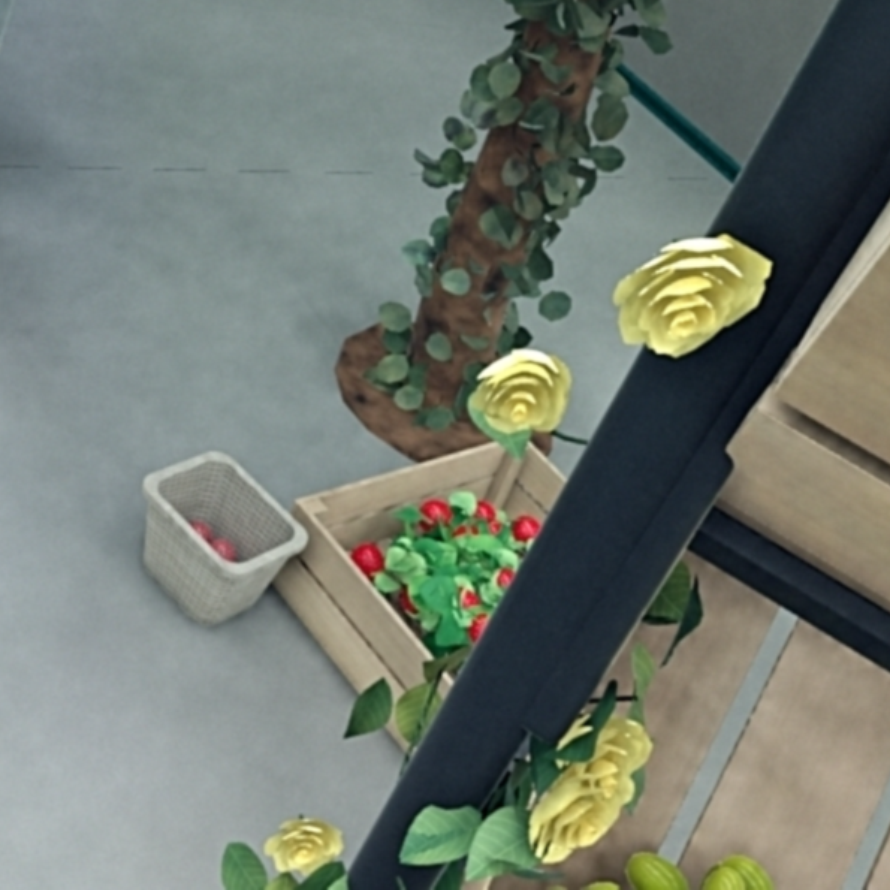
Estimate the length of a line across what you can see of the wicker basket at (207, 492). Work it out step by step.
True size ≈ 20.6 cm
Edges: (149, 475), (263, 589)
Size in pixels = √((263 - 149)² + (589 - 475)²) = 161 px
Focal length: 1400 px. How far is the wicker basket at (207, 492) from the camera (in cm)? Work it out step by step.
Distance = focal length · true size / size in pixels = 1400 · 20.6 / 161 = 179.1 cm
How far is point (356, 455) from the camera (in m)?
2.191
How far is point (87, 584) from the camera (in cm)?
177.9
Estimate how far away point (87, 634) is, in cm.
171.4
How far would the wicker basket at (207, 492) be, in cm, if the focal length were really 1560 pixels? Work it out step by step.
Distance = focal length · true size / size in pixels = 1560 · 20.6 / 161 = 199.6 cm
